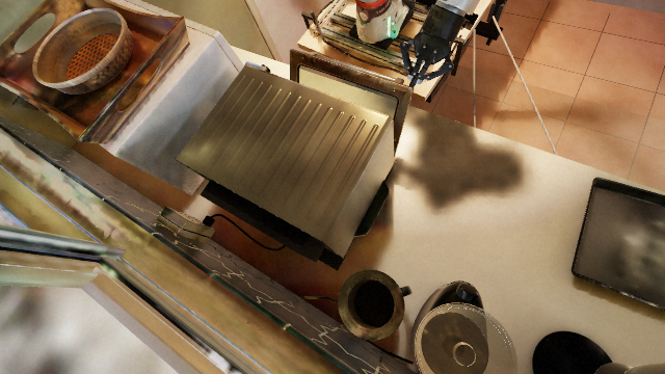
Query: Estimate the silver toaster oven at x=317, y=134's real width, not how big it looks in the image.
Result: approx. 48 centimeters
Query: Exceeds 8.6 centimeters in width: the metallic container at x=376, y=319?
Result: yep
